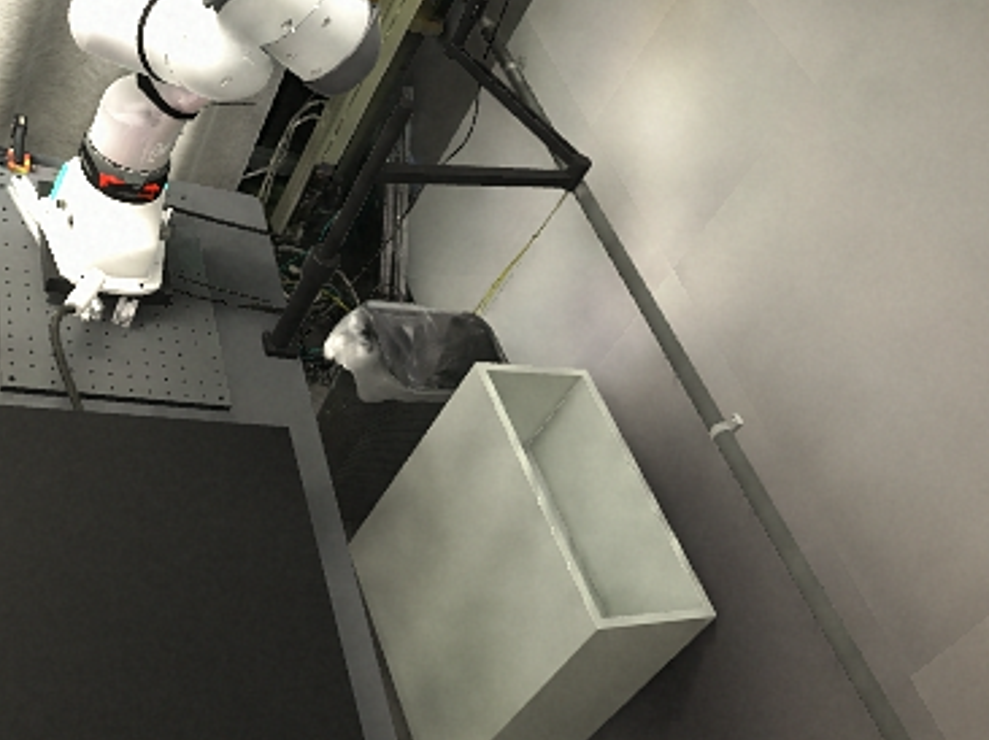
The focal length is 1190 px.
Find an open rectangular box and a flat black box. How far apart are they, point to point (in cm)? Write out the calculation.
Open rectangular box: pixel (493, 684), depth ≈ 231.7 cm
Flat black box: pixel (104, 541), depth ≈ 133.1 cm
Gap across the image ≈ 61.9 cm
Depth gap = 231.7 − 133.1 = 98.6 cm
Total distance = √(gap across the image² + depth gap²) = √(61.9² + 98.6²) = 116.4 cm
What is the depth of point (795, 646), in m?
2.107
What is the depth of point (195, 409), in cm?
165.9
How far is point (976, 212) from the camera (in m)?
1.898
